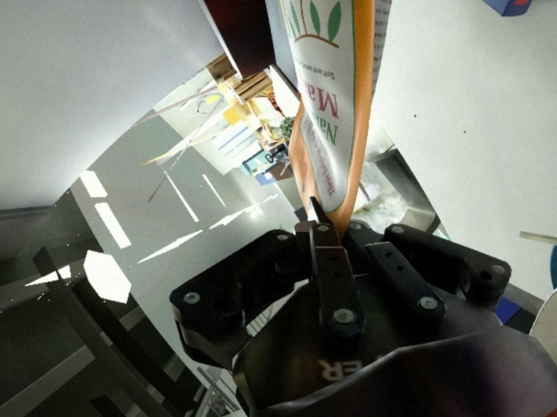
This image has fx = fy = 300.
- nearer the camera, the surface at (408, 212) or the surface at (501, 209): surface at (501, 209)
- Euclidean distance the surface at (505, 137) to the surface at (408, 212) (metres): 1.698
- the surface at (338, 304) depth from viewpoint (metres): 0.077
- range to the surface at (505, 137) (metres): 0.251
- Euclidean the surface at (422, 13)–the surface at (501, 209) (metres): 0.276
